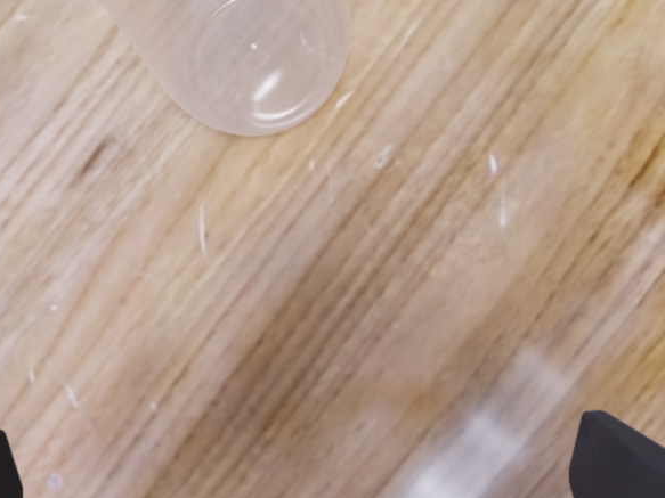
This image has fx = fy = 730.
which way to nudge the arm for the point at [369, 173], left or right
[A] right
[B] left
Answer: A
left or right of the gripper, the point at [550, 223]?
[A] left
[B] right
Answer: B
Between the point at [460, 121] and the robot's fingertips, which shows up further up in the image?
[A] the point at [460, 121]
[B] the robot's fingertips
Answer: A
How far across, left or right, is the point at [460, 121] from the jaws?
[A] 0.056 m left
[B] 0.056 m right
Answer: B
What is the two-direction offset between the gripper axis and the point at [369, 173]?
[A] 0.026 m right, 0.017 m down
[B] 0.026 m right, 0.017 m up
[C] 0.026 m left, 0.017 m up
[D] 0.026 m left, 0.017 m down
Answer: A
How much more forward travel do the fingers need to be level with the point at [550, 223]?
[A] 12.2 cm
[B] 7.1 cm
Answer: A
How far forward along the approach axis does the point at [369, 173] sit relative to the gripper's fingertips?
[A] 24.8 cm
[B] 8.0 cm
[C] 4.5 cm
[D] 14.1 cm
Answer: D
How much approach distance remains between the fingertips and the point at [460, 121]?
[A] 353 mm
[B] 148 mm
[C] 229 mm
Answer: B
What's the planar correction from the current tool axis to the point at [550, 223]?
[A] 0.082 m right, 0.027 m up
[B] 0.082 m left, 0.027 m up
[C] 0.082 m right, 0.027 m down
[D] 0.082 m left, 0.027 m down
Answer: C
